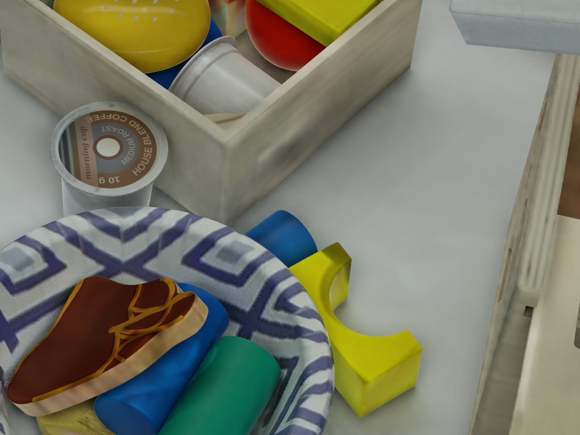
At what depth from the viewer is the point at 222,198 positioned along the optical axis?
78.6cm

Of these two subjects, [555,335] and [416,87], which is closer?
[555,335]

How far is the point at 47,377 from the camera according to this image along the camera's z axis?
2.384 ft

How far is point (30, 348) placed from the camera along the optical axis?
76.0 cm

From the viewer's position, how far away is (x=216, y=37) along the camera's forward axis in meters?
0.837

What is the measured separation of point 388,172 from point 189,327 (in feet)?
0.518

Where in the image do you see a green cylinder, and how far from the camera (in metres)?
(252, 371), 0.724 metres

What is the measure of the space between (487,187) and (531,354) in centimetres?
21.6

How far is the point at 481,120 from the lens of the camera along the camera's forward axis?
853 millimetres

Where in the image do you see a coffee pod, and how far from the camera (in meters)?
(130, 148), 0.771 meters

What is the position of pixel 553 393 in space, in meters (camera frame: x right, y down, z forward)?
(0.086, 0.058, 0.614)

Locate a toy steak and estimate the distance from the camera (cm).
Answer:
(103, 319), 73.5 cm

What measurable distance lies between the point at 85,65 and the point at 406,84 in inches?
6.11

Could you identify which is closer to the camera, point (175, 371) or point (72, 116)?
point (175, 371)

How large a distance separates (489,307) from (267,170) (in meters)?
0.111

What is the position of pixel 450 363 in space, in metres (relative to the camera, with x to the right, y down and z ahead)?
(0.066, 0.060, 0.773)

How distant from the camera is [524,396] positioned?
613mm

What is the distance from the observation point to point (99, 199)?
76.7 cm

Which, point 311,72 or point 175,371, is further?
point 311,72

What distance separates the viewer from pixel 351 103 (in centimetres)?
83.6
